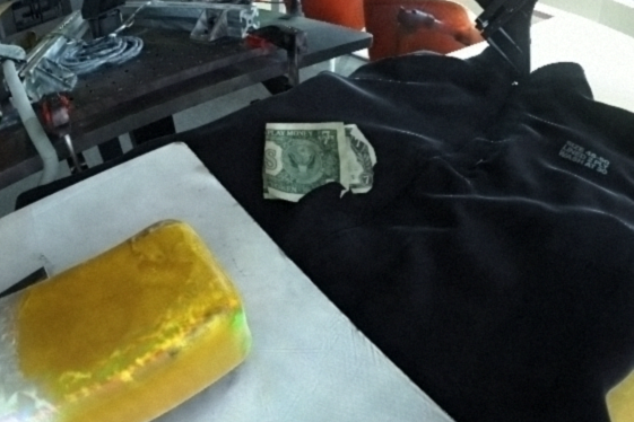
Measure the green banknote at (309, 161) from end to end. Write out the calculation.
Real size ≈ 9.0 cm
Edges: (263, 162), (376, 160)
Size in pixels = √((376 − 263)² + (162 − 160)²) = 113 px
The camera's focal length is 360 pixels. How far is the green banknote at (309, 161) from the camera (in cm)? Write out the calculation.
Distance = focal length × real size ÷ size in pixels = 360 × 9.0 ÷ 113 = 28.7 cm
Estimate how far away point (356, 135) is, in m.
0.284
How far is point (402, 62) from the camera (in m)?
0.422
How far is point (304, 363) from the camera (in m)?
0.142
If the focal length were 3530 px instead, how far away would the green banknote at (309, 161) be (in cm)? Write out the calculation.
Distance = focal length × real size ÷ size in pixels = 3530 × 9.0 ÷ 113 = 281.2 cm
